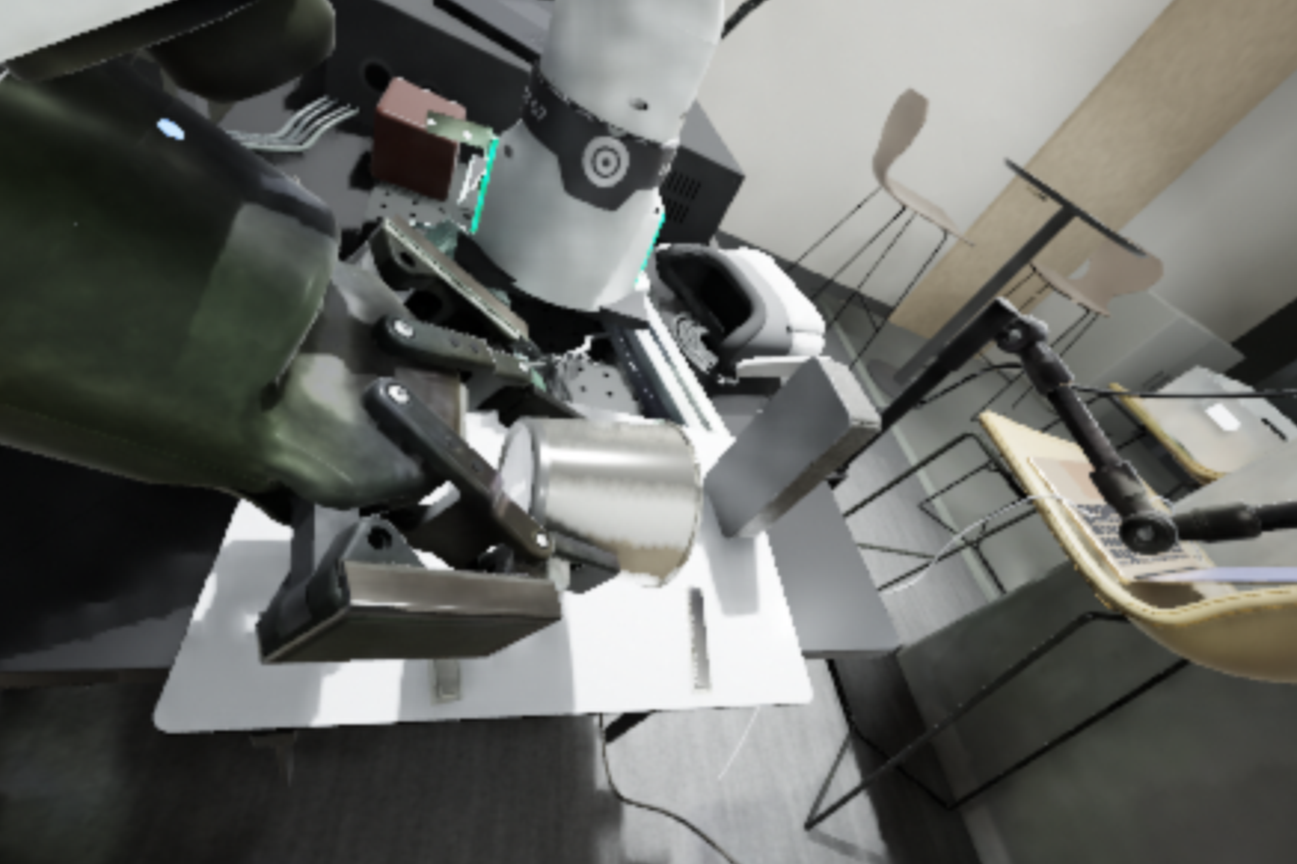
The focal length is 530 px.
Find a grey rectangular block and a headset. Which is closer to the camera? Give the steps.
Grey rectangular block: at (764, 461), depth ≈ 32.6 cm
Headset: at (755, 304), depth ≈ 55.5 cm
Depths: 32.6 < 55.5
Answer: grey rectangular block
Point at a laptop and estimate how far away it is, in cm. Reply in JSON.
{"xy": [1099, 527], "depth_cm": 78.6}
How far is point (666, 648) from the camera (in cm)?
28.7
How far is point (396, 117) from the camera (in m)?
0.488
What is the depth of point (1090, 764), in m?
1.066
